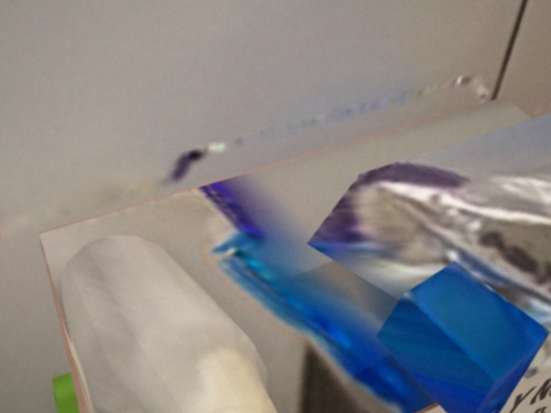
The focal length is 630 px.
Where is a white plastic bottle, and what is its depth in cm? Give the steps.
Position in the image: (145, 312)
Edges: (79, 378), (210, 297)
Size in pixels = √((210 − 79)² + (378 − 297)²) = 154 px
Actual size ≈ 3.4 cm
Distance = focal length × actual size / size in pixels = 630 × 3.4 / 154 = 13.9 cm
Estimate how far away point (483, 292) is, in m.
0.14
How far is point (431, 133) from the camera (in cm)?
24.6
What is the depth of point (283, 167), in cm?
22.2
